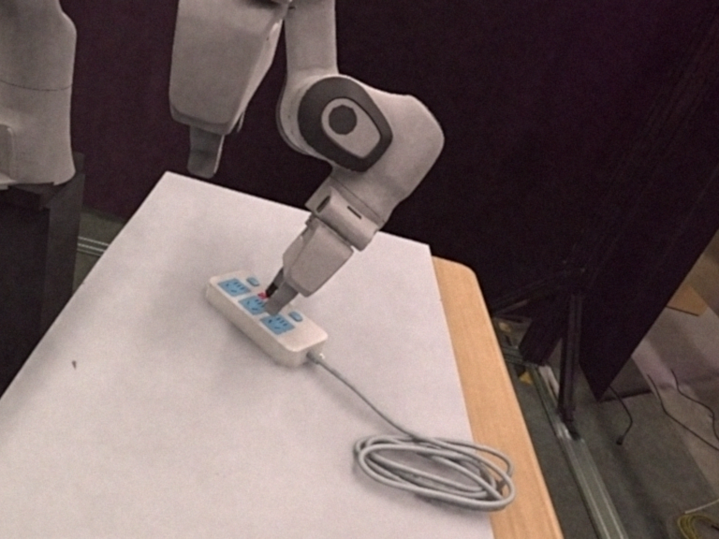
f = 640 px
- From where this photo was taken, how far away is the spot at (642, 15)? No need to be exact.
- Roughly 1.9 metres
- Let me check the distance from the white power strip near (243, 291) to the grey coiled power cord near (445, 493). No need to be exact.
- Roughly 0.4 metres
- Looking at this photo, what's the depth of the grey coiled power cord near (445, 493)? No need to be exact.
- Roughly 0.7 metres
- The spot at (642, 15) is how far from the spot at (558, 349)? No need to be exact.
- Roughly 1.1 metres
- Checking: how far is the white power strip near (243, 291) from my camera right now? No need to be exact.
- Roughly 0.8 metres
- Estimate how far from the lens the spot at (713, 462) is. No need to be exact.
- Roughly 2.1 metres
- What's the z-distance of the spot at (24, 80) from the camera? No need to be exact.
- Roughly 0.8 metres
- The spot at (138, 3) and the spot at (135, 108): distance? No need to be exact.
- Roughly 0.3 metres
